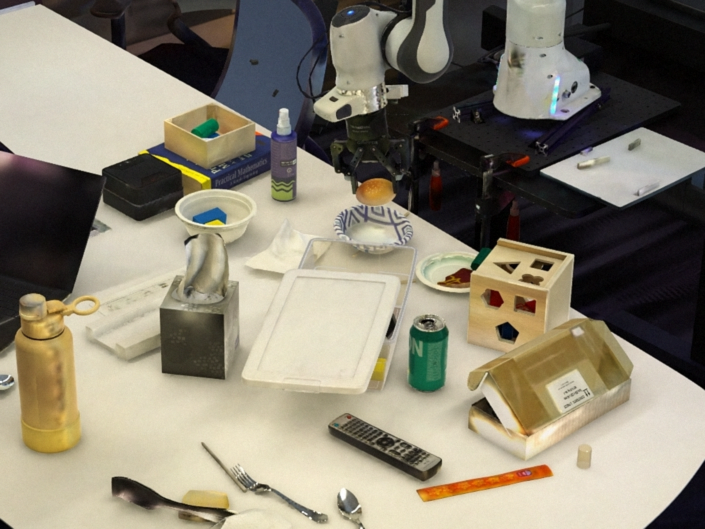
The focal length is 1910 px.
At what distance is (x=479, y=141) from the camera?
366.6cm

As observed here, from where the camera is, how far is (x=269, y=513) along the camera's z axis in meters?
2.837

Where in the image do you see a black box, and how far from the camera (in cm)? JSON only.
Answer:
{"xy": [156, 181], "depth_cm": 368.4}

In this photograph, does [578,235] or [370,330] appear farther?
[578,235]

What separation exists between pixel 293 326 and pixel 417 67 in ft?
1.687

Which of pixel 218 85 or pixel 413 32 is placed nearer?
pixel 413 32

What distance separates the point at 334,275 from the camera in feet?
10.698

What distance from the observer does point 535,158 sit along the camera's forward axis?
3603 mm

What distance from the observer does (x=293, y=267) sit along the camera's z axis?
11.506 ft

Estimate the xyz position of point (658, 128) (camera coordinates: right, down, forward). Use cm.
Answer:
(60.2, -26.8, 376.4)

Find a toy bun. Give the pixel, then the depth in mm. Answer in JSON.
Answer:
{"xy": [372, 193], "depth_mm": 3473}

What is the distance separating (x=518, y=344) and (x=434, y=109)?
2.335 ft

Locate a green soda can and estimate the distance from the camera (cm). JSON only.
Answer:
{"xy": [423, 360], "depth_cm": 315.1}

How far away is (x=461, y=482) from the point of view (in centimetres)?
296.4

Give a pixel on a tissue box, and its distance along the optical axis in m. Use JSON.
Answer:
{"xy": [193, 337], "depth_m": 3.179}

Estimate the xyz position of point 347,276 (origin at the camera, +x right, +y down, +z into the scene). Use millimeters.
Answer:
(-9, 21, 3257)

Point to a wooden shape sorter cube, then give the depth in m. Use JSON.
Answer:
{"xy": [549, 295], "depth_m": 3.223}

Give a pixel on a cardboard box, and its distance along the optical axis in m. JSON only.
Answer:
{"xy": [591, 365], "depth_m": 3.127}

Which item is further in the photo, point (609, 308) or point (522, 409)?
point (609, 308)

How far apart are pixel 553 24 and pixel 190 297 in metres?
0.900

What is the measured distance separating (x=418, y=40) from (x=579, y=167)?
466 millimetres

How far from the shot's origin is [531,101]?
11.943 feet

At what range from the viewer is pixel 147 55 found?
5036 millimetres
